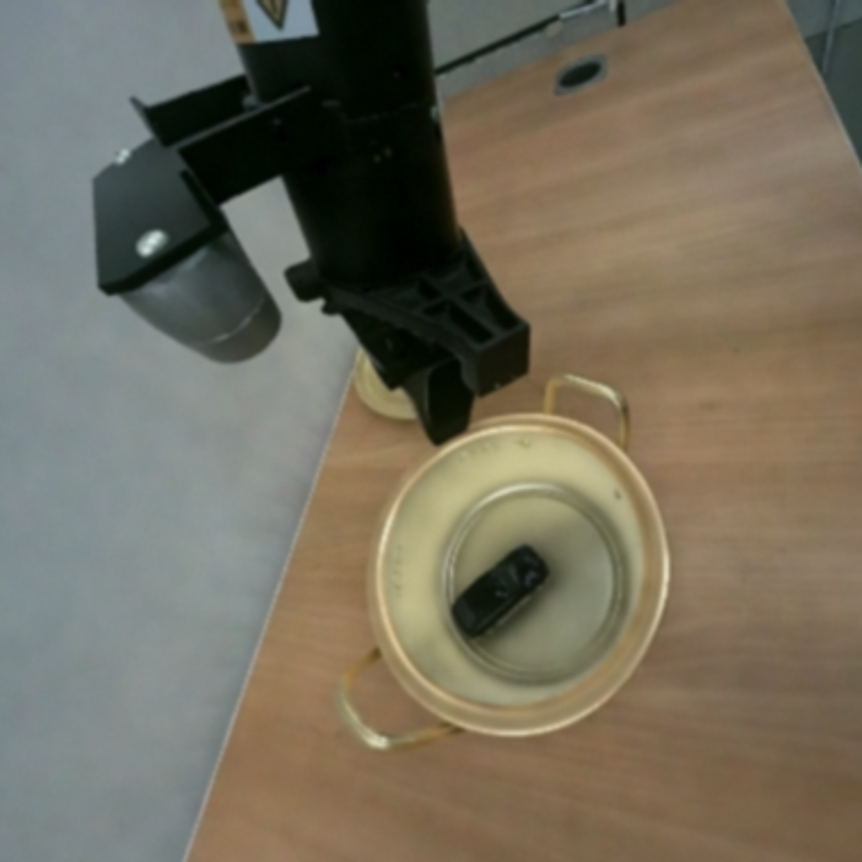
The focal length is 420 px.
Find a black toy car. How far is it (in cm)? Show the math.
Location: (521, 569)
Edges: (459, 627), (540, 555)
Span in pixels = √((540 - 459)² + (627 - 555)²) = 108 px
True span ≈ 6.7 cm
Distance = focal length · true span / span in pixels = 420 · 6.7 / 108 = 26.1 cm
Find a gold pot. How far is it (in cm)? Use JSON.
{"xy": [597, 483], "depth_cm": 25.4}
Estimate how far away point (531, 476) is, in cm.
29.9
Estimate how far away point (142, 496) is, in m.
0.259
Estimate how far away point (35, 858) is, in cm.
20.9
